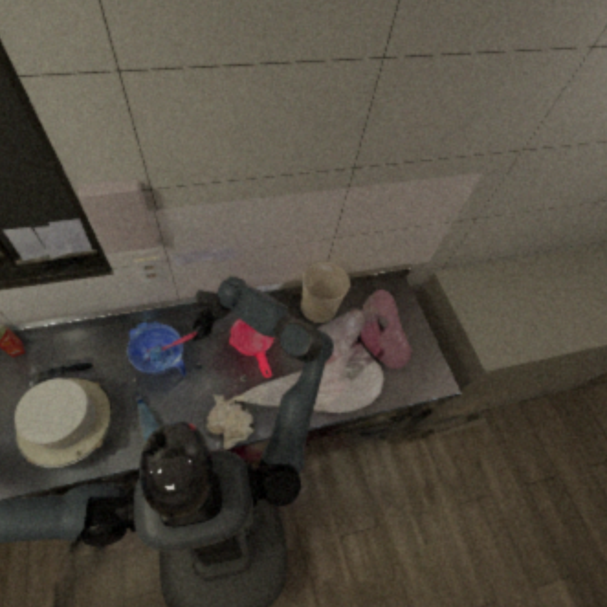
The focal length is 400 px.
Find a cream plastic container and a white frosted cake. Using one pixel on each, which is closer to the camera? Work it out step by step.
Cream plastic container: pixel (321, 286), depth ≈ 173.2 cm
White frosted cake: pixel (68, 408), depth ≈ 122.3 cm
Depths: 122.3 < 173.2
Closer to the camera: white frosted cake
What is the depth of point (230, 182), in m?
1.174
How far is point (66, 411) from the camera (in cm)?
121.8
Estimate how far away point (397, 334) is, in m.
1.591
